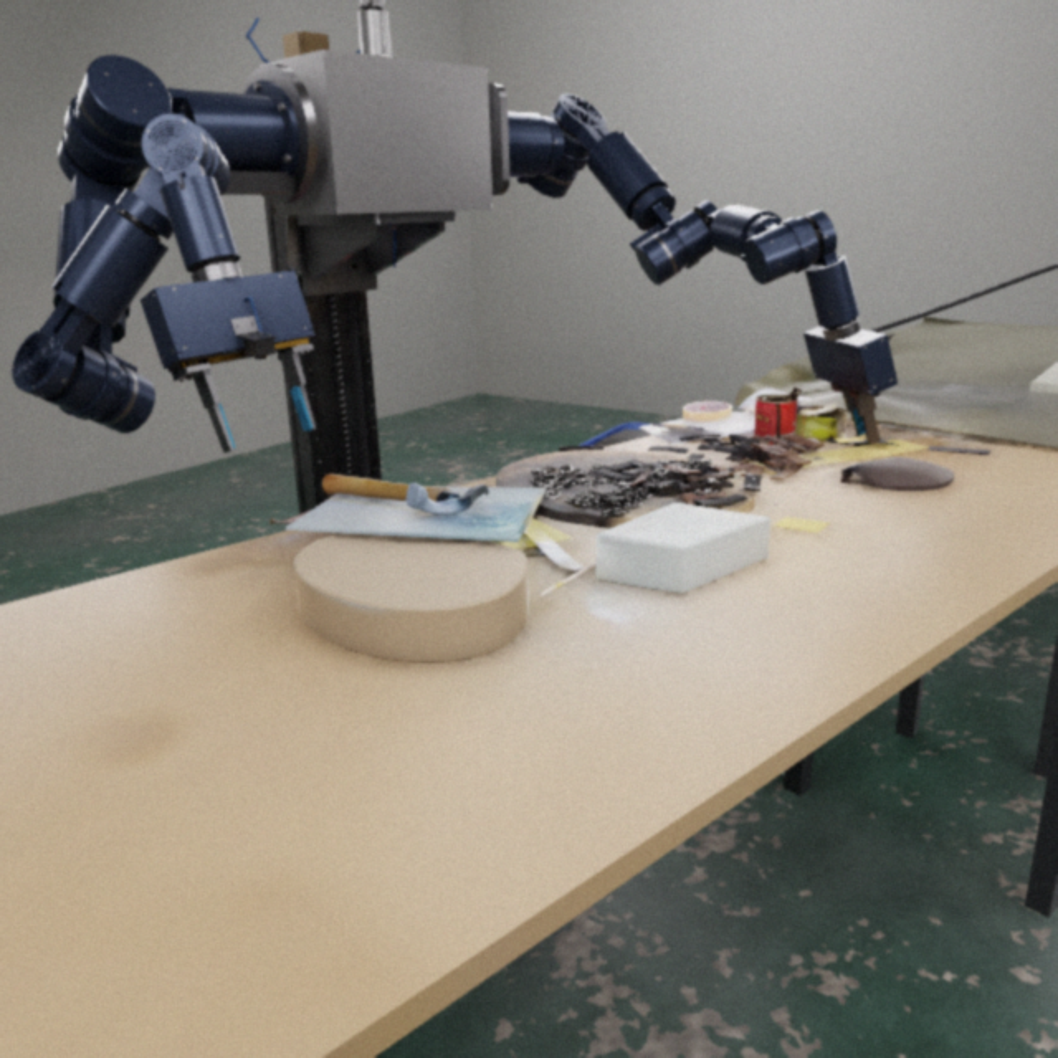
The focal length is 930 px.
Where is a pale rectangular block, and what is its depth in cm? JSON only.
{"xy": [673, 552], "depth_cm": 89.5}
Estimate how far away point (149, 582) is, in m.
0.98
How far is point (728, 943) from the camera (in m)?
1.41
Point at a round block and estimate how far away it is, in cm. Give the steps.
Position in the image: (400, 581)
Edge pixels: (297, 593), (528, 605)
Apparent size = sqrt((528 - 297)**2 + (605 - 593)**2) = 231 px
Real size ~ 21.1 cm
Distance = focal length * real size / apparent size = 930 * 21.1 / 231 = 84.9 cm
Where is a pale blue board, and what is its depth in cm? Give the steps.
Position in the image: (495, 509)
Edge pixels: (304, 514), (533, 514)
Apparent size = 533 - 304 = 229 px
Real size ~ 25.3 cm
Distance = focal length * real size / apparent size = 930 * 25.3 / 229 = 102.7 cm
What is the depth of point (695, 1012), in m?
1.29
